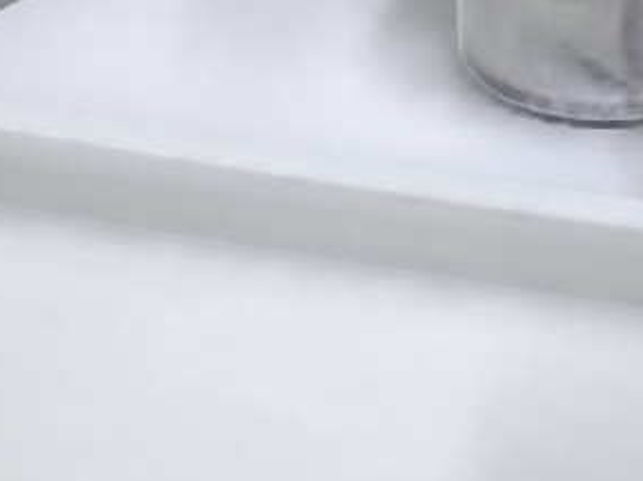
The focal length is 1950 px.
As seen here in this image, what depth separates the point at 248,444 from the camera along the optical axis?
44.8 cm

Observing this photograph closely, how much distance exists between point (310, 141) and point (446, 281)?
0.295 feet

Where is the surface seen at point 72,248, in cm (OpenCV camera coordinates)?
(-6.6, 0.2, 51.7)

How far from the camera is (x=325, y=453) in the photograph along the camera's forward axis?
44.4 centimetres

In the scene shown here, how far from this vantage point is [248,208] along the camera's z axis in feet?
1.664

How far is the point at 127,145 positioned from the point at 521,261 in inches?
4.31

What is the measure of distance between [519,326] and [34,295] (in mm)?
125

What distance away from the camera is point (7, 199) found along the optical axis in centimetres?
53.0

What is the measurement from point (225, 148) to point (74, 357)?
0.234 ft

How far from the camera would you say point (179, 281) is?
502 mm

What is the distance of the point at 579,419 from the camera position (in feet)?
1.473

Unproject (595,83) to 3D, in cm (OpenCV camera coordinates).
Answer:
(7.8, -4.5, 55.3)

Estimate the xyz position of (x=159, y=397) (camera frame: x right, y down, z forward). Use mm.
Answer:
(-39, 37, 464)

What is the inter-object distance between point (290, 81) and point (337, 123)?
0.097ft

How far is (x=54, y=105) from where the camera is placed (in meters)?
0.590

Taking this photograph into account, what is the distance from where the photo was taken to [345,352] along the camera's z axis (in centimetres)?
47.4

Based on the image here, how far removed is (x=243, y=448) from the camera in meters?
0.447

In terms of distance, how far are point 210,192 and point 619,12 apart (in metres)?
0.126
